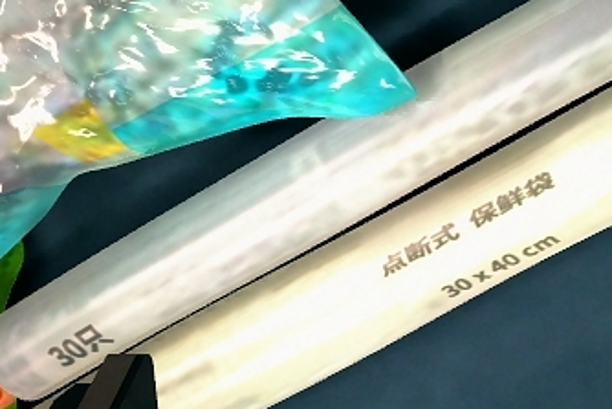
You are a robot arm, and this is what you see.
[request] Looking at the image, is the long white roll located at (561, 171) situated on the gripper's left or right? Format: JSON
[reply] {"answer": "right"}
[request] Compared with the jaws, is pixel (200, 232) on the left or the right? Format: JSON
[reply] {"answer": "left"}
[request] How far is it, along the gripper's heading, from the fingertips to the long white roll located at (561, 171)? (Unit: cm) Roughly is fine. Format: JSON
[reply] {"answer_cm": 17}
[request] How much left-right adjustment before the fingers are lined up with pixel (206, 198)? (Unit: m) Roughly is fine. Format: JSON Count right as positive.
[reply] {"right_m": -0.07}
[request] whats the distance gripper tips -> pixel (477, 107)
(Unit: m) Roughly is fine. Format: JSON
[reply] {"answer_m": 0.17}
